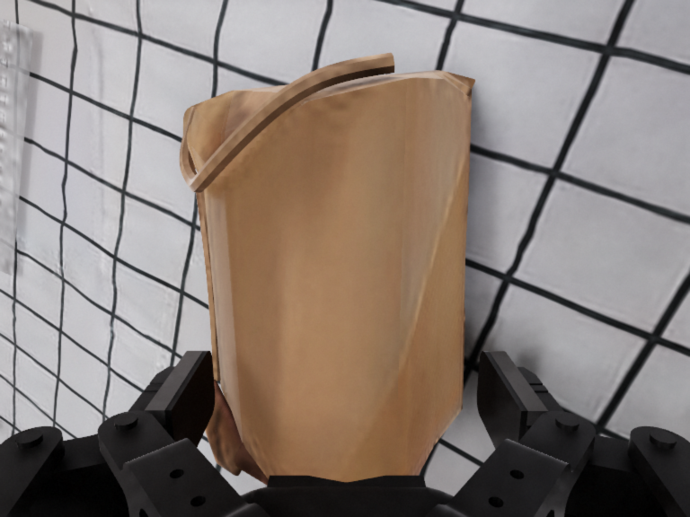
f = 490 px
Q: Who's closer to the camera, the point at (x=547, y=446) or the brown paper container at (x=339, y=363)?
1) the brown paper container at (x=339, y=363)
2) the point at (x=547, y=446)
A: 2)
Q: What's the distance to the point at (x=269, y=88) from the camera position?
1) 18 centimetres
2) 8 centimetres
A: 1)
Q: What's the z-distance of the point at (x=664, y=477) from the camera?
1) 6 centimetres
2) 10 centimetres
A: 2)
Q: Is the point at (x=485, y=378) at less than 20 centimetres from the camera?
1) No
2) Yes
A: 2)
Q: need distance the brown paper container at (x=339, y=363) to the point at (x=278, y=195)
1) 10 centimetres
2) 5 centimetres
A: 2)
Q: I'd like the distance from the camera to the point at (x=278, y=195).
1) 20 centimetres
2) 14 centimetres
A: 2)
